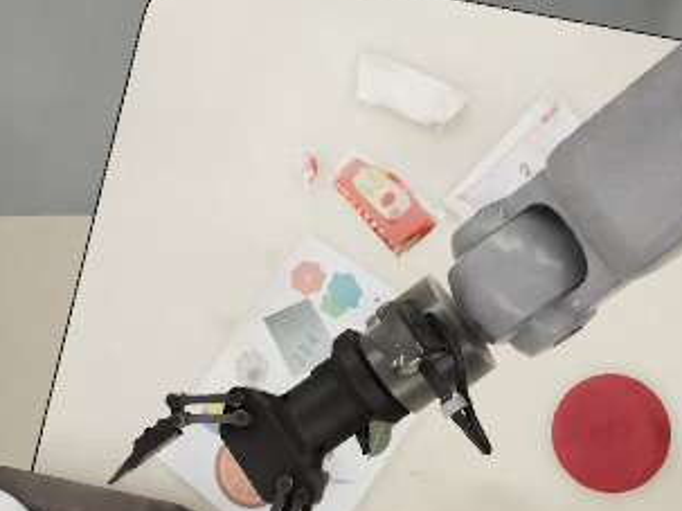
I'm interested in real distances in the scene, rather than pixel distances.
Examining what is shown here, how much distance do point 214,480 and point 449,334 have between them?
0.33m

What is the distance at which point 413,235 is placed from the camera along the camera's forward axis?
65.84 inches

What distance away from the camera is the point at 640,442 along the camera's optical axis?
164.0 cm

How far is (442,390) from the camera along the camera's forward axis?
1.36 metres

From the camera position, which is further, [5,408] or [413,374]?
[5,408]

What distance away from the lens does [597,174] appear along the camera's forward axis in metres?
1.33

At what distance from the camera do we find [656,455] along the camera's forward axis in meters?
1.64

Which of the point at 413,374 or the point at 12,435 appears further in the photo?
the point at 12,435

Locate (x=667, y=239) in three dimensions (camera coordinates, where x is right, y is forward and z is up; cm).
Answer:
(19.5, 131.5, 0.9)

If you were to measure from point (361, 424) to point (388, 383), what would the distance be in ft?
0.14

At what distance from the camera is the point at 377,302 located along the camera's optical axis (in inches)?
65.56

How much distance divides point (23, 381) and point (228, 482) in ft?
1.30

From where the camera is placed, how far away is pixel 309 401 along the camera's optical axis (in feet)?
4.67

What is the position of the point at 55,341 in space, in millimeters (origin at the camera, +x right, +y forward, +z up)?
(-257, 1988, -77)

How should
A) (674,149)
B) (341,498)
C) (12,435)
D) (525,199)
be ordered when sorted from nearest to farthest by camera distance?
(674,149), (525,199), (341,498), (12,435)

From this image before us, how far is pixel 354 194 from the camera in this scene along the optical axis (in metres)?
1.68

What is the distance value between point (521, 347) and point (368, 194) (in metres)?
0.31
